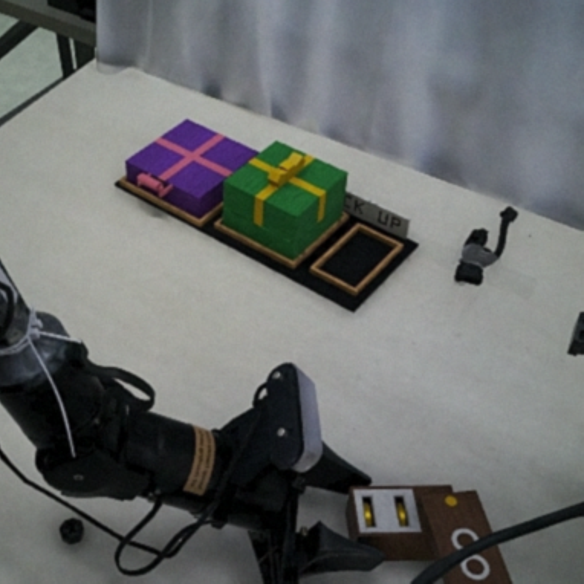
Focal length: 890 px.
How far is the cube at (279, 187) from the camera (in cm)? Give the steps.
Physical span ≈ 10.0 cm
Opposite edges: (241, 168), (330, 212)
Span in pixels = √((330 - 241)² + (212 - 168)²) = 99 px
Distance from the camera = focal length · physical span / span in pixels = 890 · 10.0 / 99 = 89.9 cm
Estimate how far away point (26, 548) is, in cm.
67.7
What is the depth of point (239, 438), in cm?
59.9
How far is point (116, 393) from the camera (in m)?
0.564
